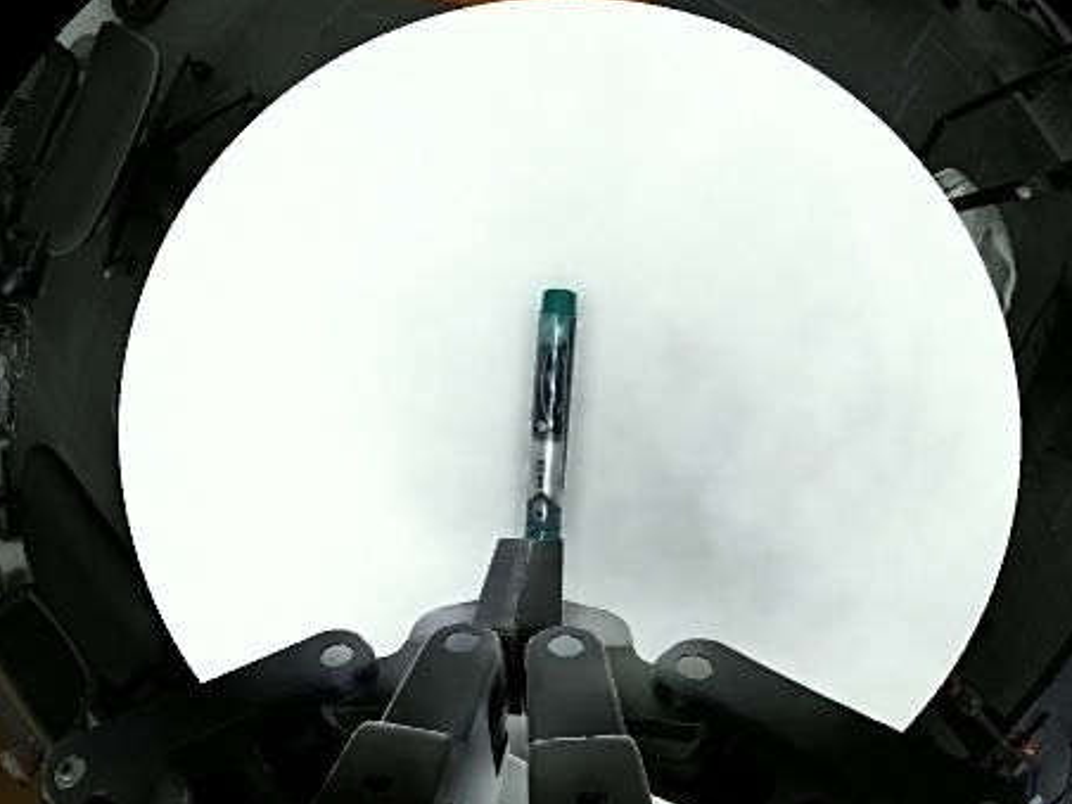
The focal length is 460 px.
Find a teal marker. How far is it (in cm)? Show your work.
Pixel: (553, 330)
Endpoints: (542, 528), (559, 289)
Apparent size = sqrt((559 - 542)^2 + (528 - 289)^2) = 240 px
Physical size: about 9.5 cm
Depth = focal length * physical size / apparent size = 460 * 9.5 / 240 = 18.2 cm
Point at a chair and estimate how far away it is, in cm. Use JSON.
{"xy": [148, 157], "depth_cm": 59.7}
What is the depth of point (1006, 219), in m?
0.717
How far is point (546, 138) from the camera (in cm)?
15.9
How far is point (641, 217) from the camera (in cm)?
16.7
